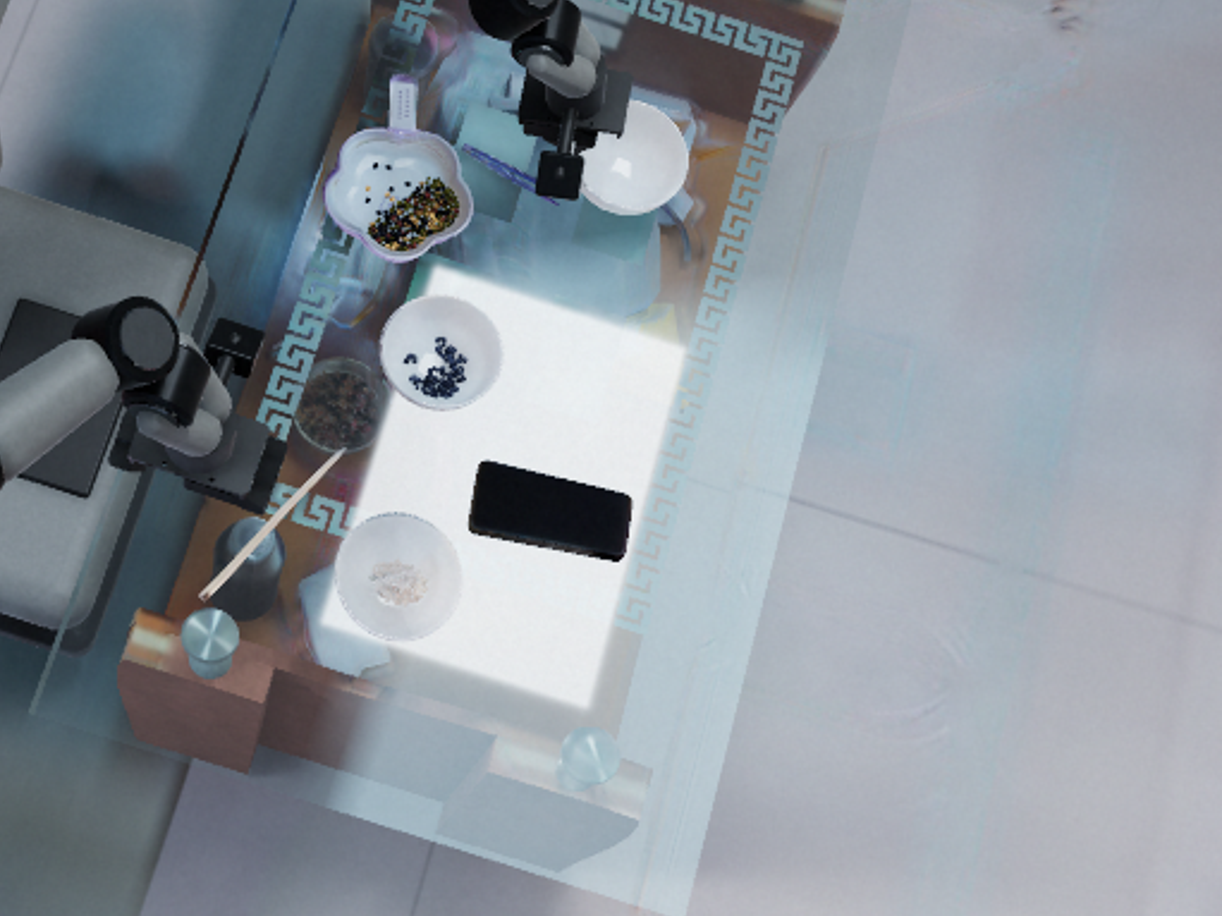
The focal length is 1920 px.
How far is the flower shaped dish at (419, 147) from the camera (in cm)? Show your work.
Real size ≈ 14.4 cm
Edge pixels: (363, 129), (427, 249)
Size in pixels = sqrt((427 - 363)^2 + (249 - 129)^2) = 136 px
Distance = focal length * real size / size in pixels = 1920 * 14.4 / 136 = 203.3 cm
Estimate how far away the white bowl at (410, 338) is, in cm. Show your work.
Real size ≈ 12.1 cm
Edge pixels: (380, 352), (504, 352)
Size in pixels = 504 - 380 = 124 px
Distance = focal length * real size / size in pixels = 1920 * 12.1 / 124 = 187.4 cm
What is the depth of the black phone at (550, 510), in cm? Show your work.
Real size ≈ 15.9 cm
Edge pixels: (471, 495), (630, 527)
Size in pixels = sqrt((630 - 471)^2 + (527 - 495)^2) = 162 px
Distance = focal length * real size / size in pixels = 1920 * 15.9 / 162 = 188.4 cm
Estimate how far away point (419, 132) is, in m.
1.948
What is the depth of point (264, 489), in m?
1.576
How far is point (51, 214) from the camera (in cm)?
217.7
